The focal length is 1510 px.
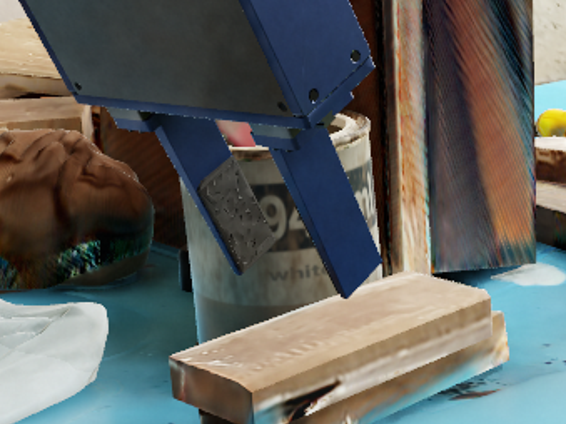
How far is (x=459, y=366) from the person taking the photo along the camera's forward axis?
29.63 inches

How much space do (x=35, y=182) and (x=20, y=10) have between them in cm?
34.6

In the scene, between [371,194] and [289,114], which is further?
[371,194]

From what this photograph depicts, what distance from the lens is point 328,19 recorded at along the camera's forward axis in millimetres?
578

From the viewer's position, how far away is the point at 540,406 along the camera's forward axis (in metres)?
0.71

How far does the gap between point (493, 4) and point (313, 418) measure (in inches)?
12.33

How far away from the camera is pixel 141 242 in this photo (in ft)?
3.15

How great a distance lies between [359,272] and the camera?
26.16 inches

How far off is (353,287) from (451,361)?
4.22 inches

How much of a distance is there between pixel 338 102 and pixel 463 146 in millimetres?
309

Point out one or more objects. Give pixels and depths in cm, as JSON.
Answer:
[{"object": "white plastic bag", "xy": [17, 349], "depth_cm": 78.1}, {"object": "short brown block", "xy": [209, 374], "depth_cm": 66.4}]

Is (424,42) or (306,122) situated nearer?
(306,122)

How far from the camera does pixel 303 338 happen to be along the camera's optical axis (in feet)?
2.28

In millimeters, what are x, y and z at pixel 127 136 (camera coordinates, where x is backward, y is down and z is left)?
(-1060, -53, 108)

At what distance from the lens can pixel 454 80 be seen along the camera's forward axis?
0.87 meters

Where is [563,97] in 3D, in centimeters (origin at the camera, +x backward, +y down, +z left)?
(-140.6, -10.7, -26.2)

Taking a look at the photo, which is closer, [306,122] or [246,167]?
[306,122]

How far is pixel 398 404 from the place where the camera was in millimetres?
717
